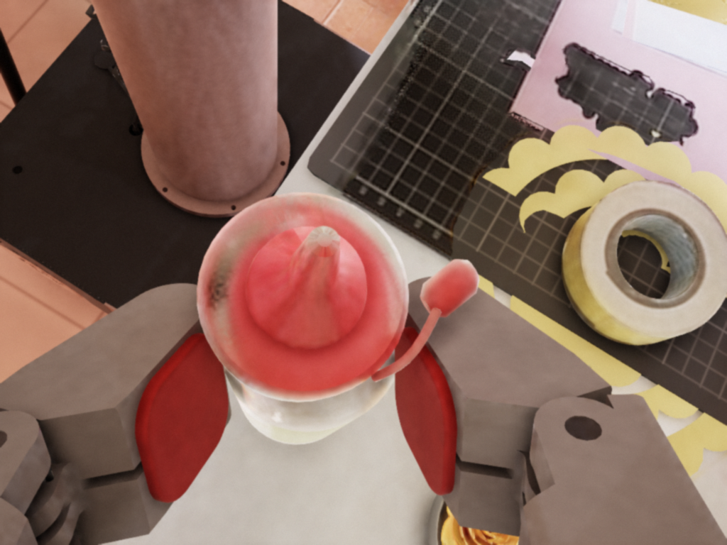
Please verify whether the lens is less than 60 centimetres from the pink paper sheet at pixel (538,89).

yes

Please verify whether the lens is less than 6.2 centimetres from pixel (532,378).

no

Please verify whether the lens is less than 17 centimetres from the yellow spiral paper flower at pixel (530,161).

no

Please verify whether the lens is less than 20 centimetres from the white paper sheet at pixel (696,45).

no

Please verify whether the lens is less than 13 centimetres from pixel (690,270).

no

Please verify whether the lens is less than 70 centimetres from the tape roll at pixel (701,274).

yes

